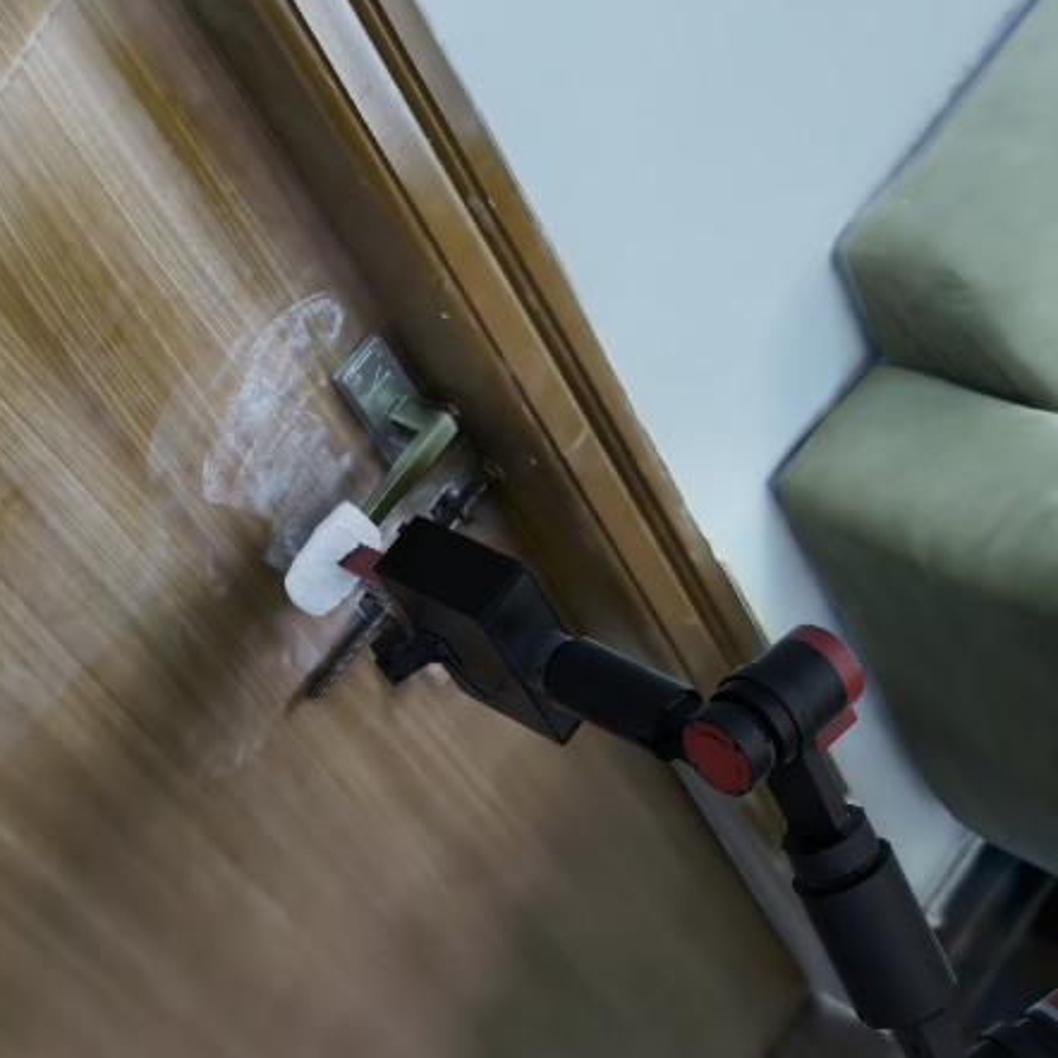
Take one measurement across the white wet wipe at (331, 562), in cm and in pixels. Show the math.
Physical size: about 7.0 cm
Opposite edges: (300, 607), (363, 517)
Size in pixels = sqrt((363 - 300)^2 + (607 - 517)^2) = 110 px
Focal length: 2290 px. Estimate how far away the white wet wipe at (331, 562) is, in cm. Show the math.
Depth = focal length * physical size / size in pixels = 2290 * 7.0 / 110 = 145.7 cm
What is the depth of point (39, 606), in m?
1.388
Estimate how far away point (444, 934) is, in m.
1.793
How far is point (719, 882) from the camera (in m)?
2.060
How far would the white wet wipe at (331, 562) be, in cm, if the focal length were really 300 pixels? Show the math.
Depth = focal length * physical size / size in pixels = 300 * 7.0 / 110 = 19.1 cm
